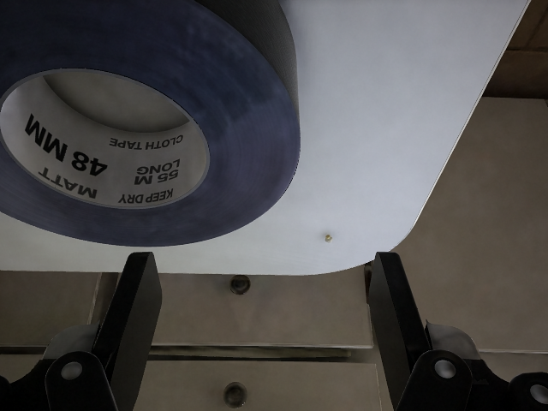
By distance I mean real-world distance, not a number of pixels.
The estimated distance from point [152, 327] to point [544, 74] is 128.3 cm.
From the lens, point [335, 8] is about 19.5 cm away.
The real-world distance between point [107, 366] and point [496, 124] is approximately 112.9 cm.
Point [496, 124] lies at roughly 107.6 cm from the camera.
Point [507, 132] appears at a camera distance of 106.4 cm.
Seen from the camera, point [480, 39] lies at a depth of 20.7 cm.
